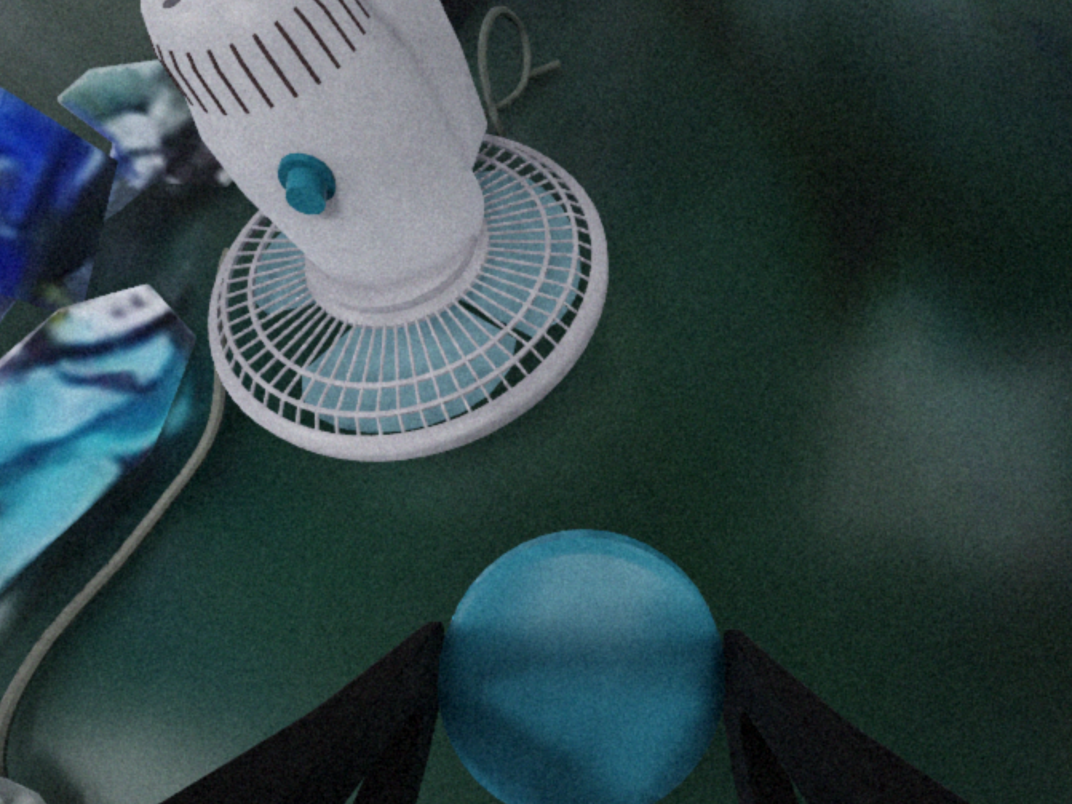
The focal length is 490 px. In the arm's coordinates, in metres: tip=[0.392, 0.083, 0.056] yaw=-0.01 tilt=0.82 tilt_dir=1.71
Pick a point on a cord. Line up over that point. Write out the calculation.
Cord: at (494, 11)
Where the gripper would land: (626, 657)
Offset right in the image ≈ -0.084 m
Offset up in the image ≈ 0.396 m
Image right, in the arm's axes = (cos(yaw), sin(yaw)) = (cos(-0.01), sin(-0.01)) = (1.000, -0.010)
Image up, in the arm's axes = (-sin(yaw), cos(yaw)) = (0.010, 1.000)
Move = offset right × image right + offset up × image up = -0.084 × (1.000, -0.010) + 0.396 × (0.010, 1.000) = (-0.080, 0.397) m
Goal = tip + move = (0.392, 0.083) + (-0.080, 0.397) = (0.312, 0.480) m
Length of the move = √((-0.080)² + 0.397²) = 0.405 m
Lined up to begin with (within 0.02 m)? 0.405 ≥ 0.02, so no
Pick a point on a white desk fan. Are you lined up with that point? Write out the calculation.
White desk fan: at (337, 85)
Where the gripper would land: (626, 657)
Offset right in the image ≈ -0.091 m
Offset up in the image ≈ 0.178 m
Image right, in the arm's axes = (cos(yaw), sin(yaw)) = (cos(-0.01), sin(-0.01)) = (1.000, -0.010)
Image up, in the arm's axes = (-sin(yaw), cos(yaw)) = (0.010, 1.000)
Move = offset right × image right + offset up × image up = -0.091 × (1.000, -0.010) + 0.178 × (0.010, 1.000) = (-0.089, 0.179) m
Goal = tip + move = (0.392, 0.083) + (-0.089, 0.179) = (0.303, 0.262) m
Length of the move = √((-0.089)² + 0.179²) = 0.200 m
Lined up (within 0.02 m)? 0.200 ≥ 0.02, so no
